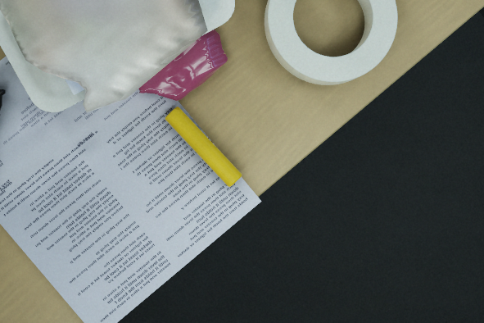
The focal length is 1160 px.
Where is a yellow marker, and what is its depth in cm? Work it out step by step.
Position in the image: (183, 129)
Edge pixels: (170, 111), (236, 181)
Apparent size = sqrt((236 - 170)**2 + (181 - 111)**2) = 96 px
Real size ~ 9.7 cm
Distance = focal length * real size / apparent size = 1160 * 9.7 / 96 = 117.2 cm
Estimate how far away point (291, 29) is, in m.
1.15
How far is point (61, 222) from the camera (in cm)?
116.8
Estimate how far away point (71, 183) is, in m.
1.17
